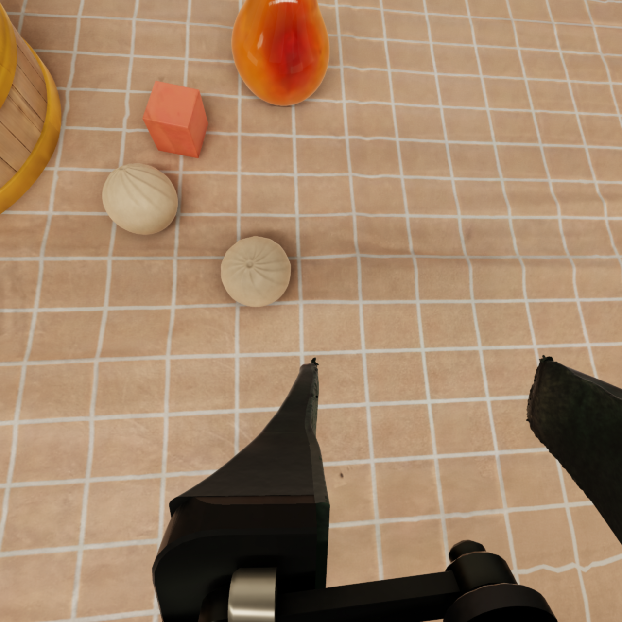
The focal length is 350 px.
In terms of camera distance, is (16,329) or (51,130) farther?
(51,130)

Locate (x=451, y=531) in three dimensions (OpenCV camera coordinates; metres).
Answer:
(0.098, 0.154, 0.246)

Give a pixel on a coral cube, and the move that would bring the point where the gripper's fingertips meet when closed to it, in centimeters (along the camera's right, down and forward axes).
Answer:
(179, 107), offset (-13.9, -18.0, 14.6)

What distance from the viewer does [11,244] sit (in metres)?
0.263

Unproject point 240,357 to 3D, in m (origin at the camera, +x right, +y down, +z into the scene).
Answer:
(-0.051, 0.034, 0.259)

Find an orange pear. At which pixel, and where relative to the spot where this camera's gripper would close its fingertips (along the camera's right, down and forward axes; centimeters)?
[273, 33], offset (-6.7, -22.8, 13.5)

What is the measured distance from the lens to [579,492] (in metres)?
0.262

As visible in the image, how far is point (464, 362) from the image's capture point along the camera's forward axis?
0.911ft

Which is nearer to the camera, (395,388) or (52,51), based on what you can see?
(395,388)

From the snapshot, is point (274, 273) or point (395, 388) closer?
point (274, 273)

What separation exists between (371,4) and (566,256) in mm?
316

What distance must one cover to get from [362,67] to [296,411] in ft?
1.209

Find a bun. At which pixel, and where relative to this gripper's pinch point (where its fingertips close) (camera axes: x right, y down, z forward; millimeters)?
(254,278), offset (-78, -48, 119)

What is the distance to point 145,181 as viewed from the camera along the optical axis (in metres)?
0.247

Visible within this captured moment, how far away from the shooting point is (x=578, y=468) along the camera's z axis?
4.11 inches

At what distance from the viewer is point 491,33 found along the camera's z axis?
0.369m

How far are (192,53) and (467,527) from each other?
1.484 feet

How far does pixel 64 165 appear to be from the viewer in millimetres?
284

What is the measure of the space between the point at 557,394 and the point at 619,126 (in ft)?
1.317

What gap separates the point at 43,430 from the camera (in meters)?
0.235
